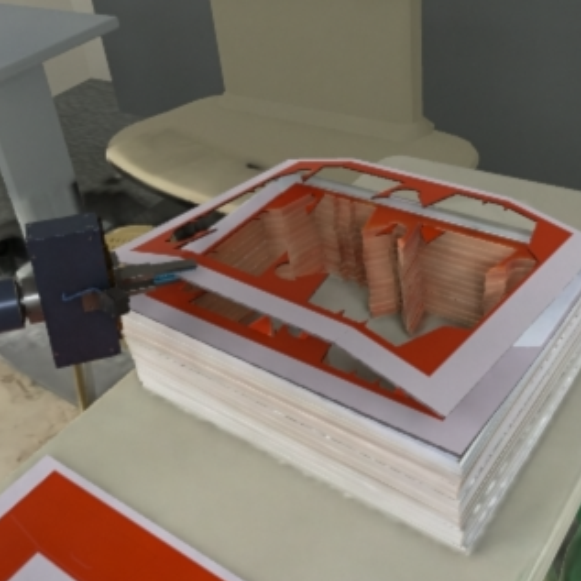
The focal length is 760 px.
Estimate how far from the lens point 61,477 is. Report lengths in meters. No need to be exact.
0.94m
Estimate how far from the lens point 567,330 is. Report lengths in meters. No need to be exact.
0.90m
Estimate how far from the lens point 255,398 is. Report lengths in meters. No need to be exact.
0.88m
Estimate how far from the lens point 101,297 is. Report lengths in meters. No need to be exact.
0.79m
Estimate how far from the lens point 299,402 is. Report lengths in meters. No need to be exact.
0.82m
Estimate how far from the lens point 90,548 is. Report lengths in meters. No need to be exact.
0.85m
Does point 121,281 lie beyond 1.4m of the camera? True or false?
false
